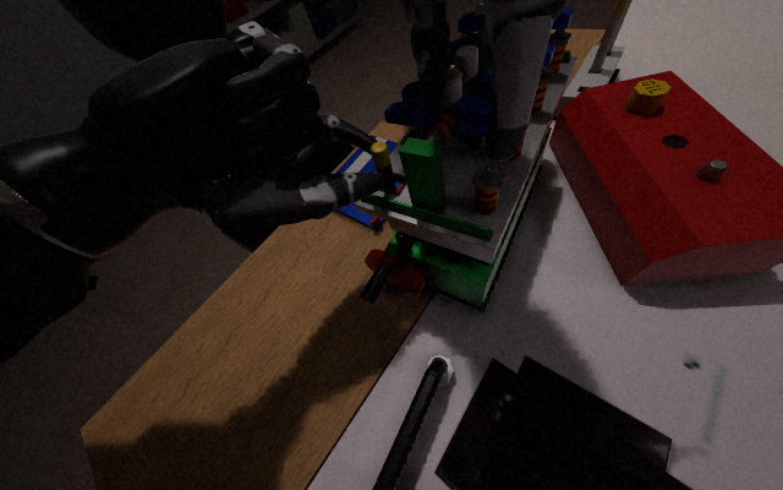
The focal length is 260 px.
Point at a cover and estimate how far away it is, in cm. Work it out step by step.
Location: (620, 140)
Endpoints: (626, 79), (727, 276)
Span in pixels = √((727 − 626)² + (276 − 79)²) = 221 px
Physical span ≈ 22.0 cm
Depth = focal length × physical span / span in pixels = 260 × 22.0 / 221 = 25.9 cm
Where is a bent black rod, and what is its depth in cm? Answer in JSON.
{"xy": [406, 437], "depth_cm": 18.9}
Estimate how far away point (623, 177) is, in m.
0.242
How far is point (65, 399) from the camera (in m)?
1.220
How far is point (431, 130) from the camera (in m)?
0.151
